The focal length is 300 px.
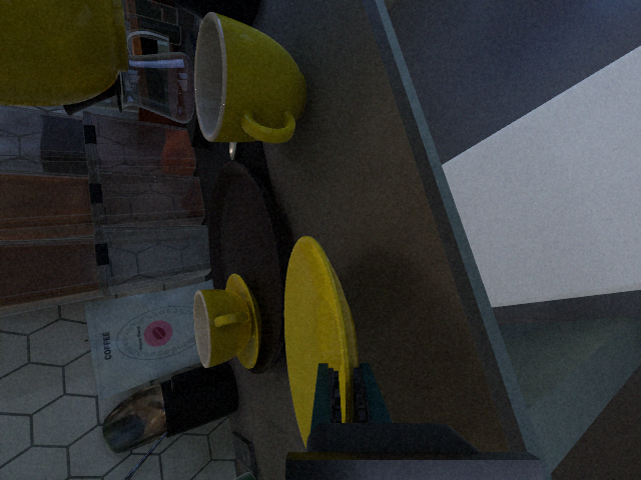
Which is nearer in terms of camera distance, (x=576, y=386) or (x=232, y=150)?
(x=232, y=150)

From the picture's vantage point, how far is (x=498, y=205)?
352 mm

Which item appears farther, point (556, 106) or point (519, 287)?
point (519, 287)

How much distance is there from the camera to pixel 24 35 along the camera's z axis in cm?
12.9

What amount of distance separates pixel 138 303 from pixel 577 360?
777 mm

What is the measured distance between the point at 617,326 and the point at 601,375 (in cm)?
20.5

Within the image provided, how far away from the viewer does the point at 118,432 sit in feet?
1.674

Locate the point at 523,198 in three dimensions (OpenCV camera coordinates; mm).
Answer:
(220, -45, 329)

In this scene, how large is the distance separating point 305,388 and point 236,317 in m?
0.153

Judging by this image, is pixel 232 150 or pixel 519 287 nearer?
pixel 519 287

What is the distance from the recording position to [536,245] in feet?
1.061

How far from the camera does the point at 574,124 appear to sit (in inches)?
11.31

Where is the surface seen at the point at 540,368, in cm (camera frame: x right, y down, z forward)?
(39.4, 23.1, 54.6)

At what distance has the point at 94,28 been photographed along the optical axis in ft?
0.476

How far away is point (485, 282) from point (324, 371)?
322 mm

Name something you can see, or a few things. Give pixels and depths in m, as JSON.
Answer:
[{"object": "glass coffee server", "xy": [173, 92], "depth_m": 0.450}, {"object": "yellow cup", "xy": [227, 331], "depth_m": 0.352}]

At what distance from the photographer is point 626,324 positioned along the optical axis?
673mm

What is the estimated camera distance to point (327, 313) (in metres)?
0.180
